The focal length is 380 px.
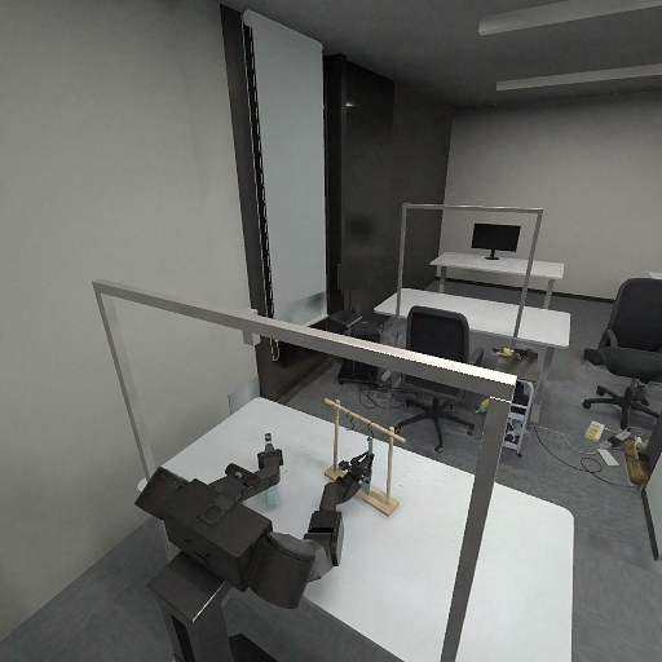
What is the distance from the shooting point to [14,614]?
179.9cm

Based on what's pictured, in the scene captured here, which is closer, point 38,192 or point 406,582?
point 406,582

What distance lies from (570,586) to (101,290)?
5.575 feet

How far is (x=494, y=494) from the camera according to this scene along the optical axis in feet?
5.093

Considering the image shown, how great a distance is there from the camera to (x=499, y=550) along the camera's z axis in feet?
4.360

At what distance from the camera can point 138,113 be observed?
1.831 meters

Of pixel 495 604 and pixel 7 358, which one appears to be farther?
pixel 7 358

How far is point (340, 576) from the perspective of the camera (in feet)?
4.106

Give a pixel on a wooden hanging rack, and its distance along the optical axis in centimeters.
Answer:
(375, 495), 153.0 centimeters

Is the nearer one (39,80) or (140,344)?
(39,80)

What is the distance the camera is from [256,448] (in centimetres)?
182.4

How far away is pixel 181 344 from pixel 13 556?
1.251 metres

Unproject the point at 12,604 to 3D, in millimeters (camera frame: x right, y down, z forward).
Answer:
(-1507, 1293, 1780)

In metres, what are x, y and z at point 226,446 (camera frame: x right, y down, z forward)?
(-0.507, 0.564, 1.835)

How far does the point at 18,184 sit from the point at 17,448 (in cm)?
112.4

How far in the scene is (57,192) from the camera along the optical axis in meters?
1.606

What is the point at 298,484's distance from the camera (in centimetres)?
161.4

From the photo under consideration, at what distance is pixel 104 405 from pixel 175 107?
63.35 inches
